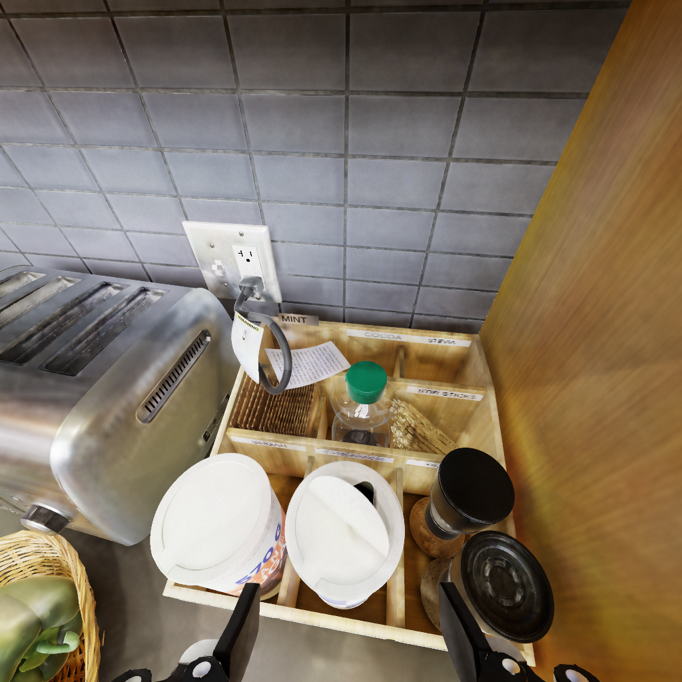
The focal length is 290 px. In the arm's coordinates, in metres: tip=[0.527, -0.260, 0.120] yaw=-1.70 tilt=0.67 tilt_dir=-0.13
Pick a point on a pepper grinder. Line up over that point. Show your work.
Pepper grinder: at (474, 495)
Spot straight below the gripper: (348, 585)
Error right in the picture: about 0.102 m
Error up in the picture: about 0.056 m
Picture right, in the arm's axes = (cos(yaw), sin(yaw)) = (cos(-1.70), sin(-1.70)) = (-0.129, -0.992)
Picture up, in the arm's axes = (-sin(yaw), cos(yaw)) = (0.992, -0.129)
Move = error right * picture right + error up * picture up = 0.102 * (-0.129, -0.992) + 0.056 * (0.992, -0.129) = (0.042, -0.108) m
Target = tip + move = (0.527, -0.260) + (0.042, -0.108) = (0.569, -0.368) m
Distance to move = sqrt(0.042^2 + (-0.108)^2) = 0.116 m
Lined up before the move (within 0.02 m)? 0.116 >= 0.02, so no
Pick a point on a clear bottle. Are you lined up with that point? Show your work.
Clear bottle: at (377, 401)
Spot straight below the gripper: (348, 585)
Error right in the picture: about 0.033 m
Error up in the picture: about 0.141 m
Picture right, in the arm's axes = (cos(yaw), sin(yaw)) = (cos(-1.70), sin(-1.70)) = (-0.129, -0.992)
Picture up, in the arm's axes = (-sin(yaw), cos(yaw)) = (0.992, -0.129)
Move = error right * picture right + error up * picture up = 0.033 * (-0.129, -0.992) + 0.141 * (0.992, -0.129) = (0.136, -0.051) m
Target = tip + move = (0.527, -0.260) + (0.136, -0.051) = (0.663, -0.311) m
Distance to move = sqrt(0.136^2 + (-0.051)^2) = 0.145 m
Lined up (within 0.02 m)? 0.145 >= 0.02, so no
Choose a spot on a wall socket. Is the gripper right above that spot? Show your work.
Wall socket: at (241, 250)
Spot straight below the gripper: (348, 585)
Error right in the picture: about -0.128 m
Error up in the picture: about 0.321 m
Picture right, in the arm's axes = (cos(yaw), sin(yaw)) = (cos(-1.70), sin(-1.70)) = (-0.129, -0.992)
Picture up, in the arm's axes = (-sin(yaw), cos(yaw)) = (0.992, -0.129)
Move = error right * picture right + error up * picture up = -0.128 * (-0.129, -0.992) + 0.321 * (0.992, -0.129) = (0.335, 0.086) m
Target = tip + move = (0.527, -0.260) + (0.335, 0.086) = (0.862, -0.174) m
Distance to move = sqrt(0.335^2 + 0.086^2) = 0.346 m
Lined up (within 0.02 m)? 0.346 >= 0.02, so no
